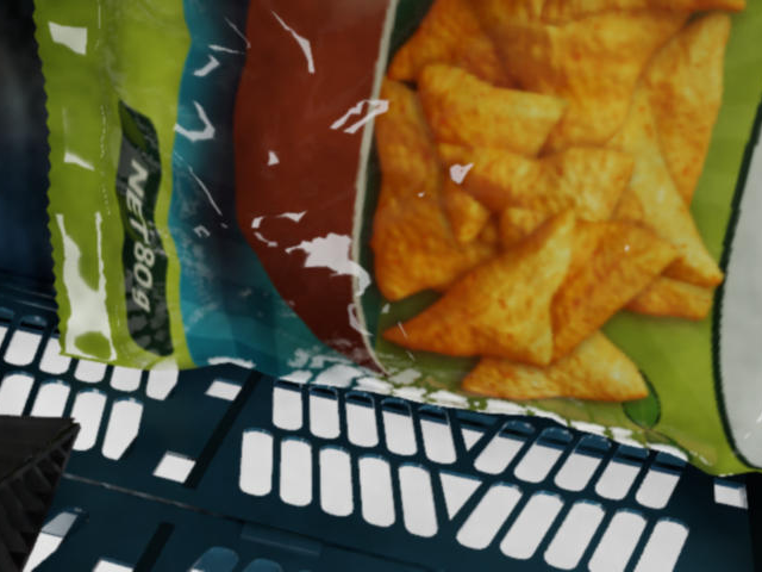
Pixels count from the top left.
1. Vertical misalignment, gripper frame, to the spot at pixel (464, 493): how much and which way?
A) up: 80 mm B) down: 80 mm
B
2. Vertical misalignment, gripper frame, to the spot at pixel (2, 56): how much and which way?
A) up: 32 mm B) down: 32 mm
A
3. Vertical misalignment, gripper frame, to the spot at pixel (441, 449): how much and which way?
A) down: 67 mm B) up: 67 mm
A
